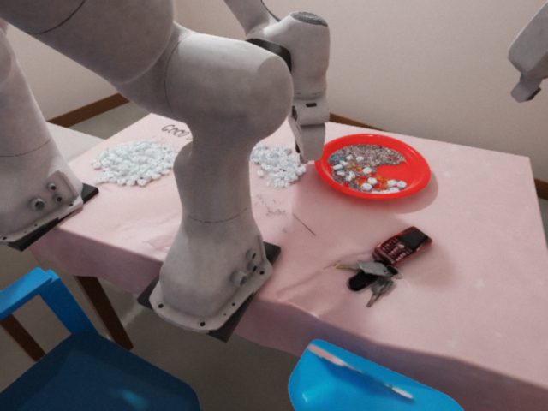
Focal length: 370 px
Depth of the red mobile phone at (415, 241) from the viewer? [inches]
27.2 inches.
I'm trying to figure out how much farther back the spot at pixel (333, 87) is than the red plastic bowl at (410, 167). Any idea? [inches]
52.8 inches.
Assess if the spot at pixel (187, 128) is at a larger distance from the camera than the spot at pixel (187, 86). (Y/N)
Y.
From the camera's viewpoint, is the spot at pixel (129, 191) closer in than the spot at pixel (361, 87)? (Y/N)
Y.
